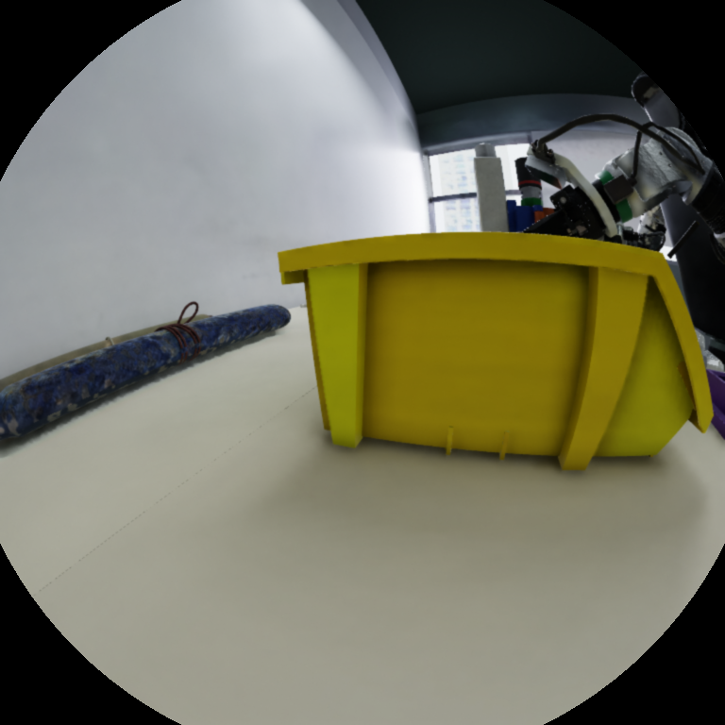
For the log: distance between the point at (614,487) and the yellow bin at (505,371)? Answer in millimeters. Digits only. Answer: 63
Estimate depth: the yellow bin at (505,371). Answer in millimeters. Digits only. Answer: 85
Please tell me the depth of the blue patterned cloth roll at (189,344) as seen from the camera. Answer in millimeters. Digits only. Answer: 242
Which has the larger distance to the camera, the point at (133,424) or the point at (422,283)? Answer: point at (133,424)
